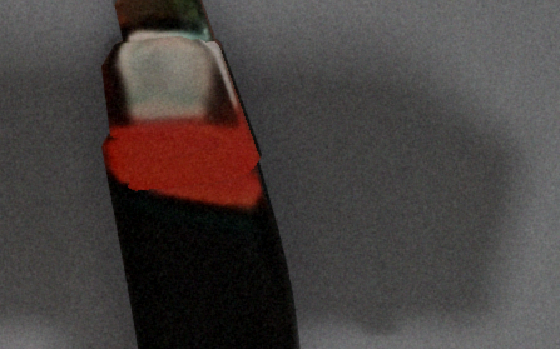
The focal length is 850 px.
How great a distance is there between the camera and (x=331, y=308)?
0.201m

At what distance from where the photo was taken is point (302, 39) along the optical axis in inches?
6.88

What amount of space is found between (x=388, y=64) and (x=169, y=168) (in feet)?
0.161

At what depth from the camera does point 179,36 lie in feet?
0.548

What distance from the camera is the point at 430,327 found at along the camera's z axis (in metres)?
0.200

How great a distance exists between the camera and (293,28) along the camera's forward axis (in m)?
0.174

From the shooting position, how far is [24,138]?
190 millimetres

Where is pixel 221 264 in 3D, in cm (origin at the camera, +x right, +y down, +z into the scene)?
(-1.2, 1.9, 17.8)

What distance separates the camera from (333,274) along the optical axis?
19.7 cm

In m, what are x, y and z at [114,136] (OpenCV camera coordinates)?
(-0.032, -0.007, 0.173)

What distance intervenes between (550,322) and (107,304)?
0.348 feet

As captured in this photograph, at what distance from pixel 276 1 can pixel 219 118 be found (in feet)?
0.085

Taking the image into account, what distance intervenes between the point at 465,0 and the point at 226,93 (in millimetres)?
51

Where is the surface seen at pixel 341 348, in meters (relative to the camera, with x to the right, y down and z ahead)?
(0.015, 0.043, 0.205)

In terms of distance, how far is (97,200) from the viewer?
195 millimetres

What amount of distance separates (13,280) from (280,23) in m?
0.089

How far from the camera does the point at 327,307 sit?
0.659ft
